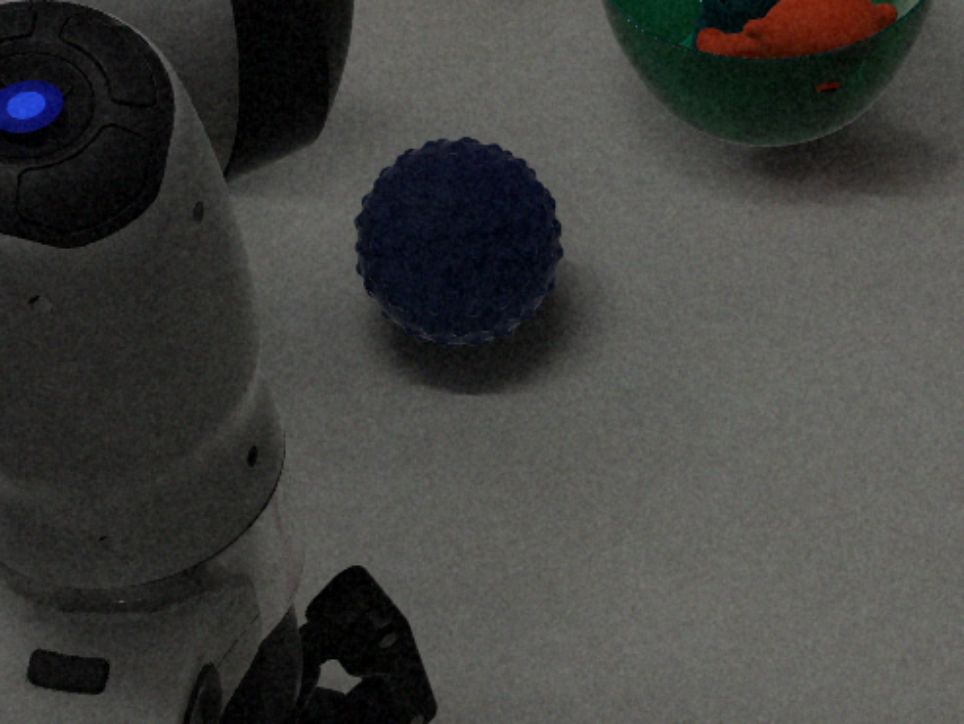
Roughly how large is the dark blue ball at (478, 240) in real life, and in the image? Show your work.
Real span ≈ 8.3 cm
Edge pixels: (356, 251), (560, 234)
Span in the image = √((560 − 356)² + (251 − 234)²) = 205 px
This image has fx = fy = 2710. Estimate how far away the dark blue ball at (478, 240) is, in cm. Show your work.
Distance = focal length × real span / span in the image = 2710 × 8.3 / 205 = 109.7 cm
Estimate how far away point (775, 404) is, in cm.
108.9
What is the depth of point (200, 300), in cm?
63.6
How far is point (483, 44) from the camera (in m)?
1.257
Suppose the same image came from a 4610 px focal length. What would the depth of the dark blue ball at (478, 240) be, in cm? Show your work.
Distance = focal length × real span / span in the image = 4610 × 8.3 / 205 = 186.6 cm
